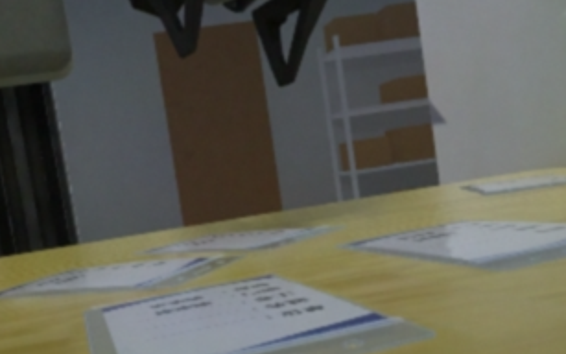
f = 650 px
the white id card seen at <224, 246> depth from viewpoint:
377 mm
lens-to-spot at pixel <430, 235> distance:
301 mm
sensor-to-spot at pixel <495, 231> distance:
284 mm
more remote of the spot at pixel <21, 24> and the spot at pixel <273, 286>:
the spot at pixel <21, 24>
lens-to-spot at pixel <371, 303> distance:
189 mm
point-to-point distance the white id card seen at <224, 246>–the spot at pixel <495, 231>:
156 mm
